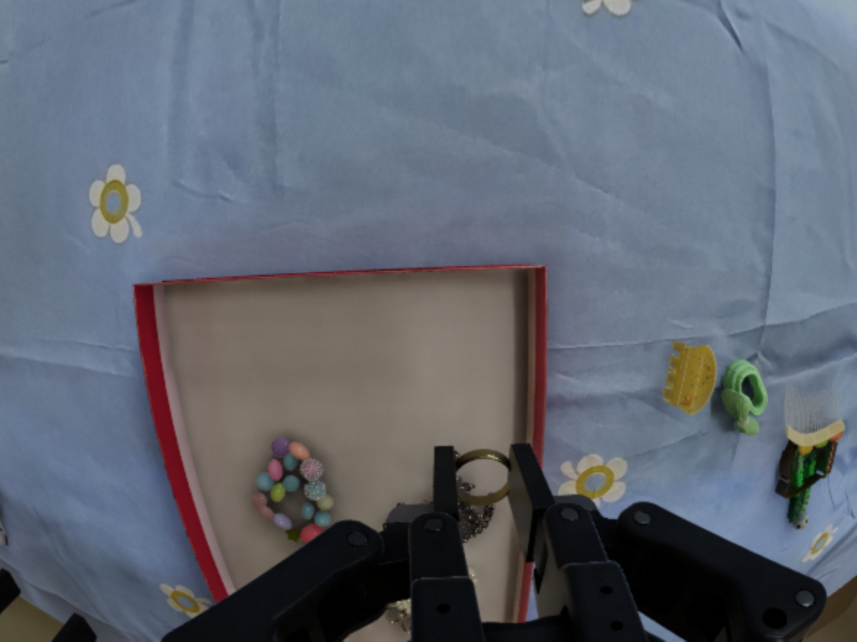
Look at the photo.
fingertip proximity the colourful beaded bracelet at (315, 493) or the green bow hair tie at (742, 402)	the colourful beaded bracelet
